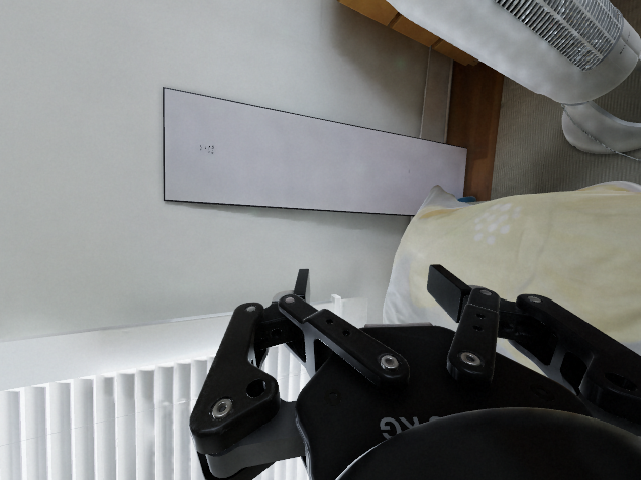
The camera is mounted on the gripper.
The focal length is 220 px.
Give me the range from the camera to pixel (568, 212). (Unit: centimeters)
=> About 27.6 cm
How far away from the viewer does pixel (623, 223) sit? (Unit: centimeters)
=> About 23.3 cm
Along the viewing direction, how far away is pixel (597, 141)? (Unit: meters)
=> About 0.622 m
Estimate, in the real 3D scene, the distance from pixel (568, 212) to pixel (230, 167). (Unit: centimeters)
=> About 78.9 cm
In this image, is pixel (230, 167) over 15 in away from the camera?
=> Yes
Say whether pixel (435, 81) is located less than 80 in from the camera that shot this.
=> Yes
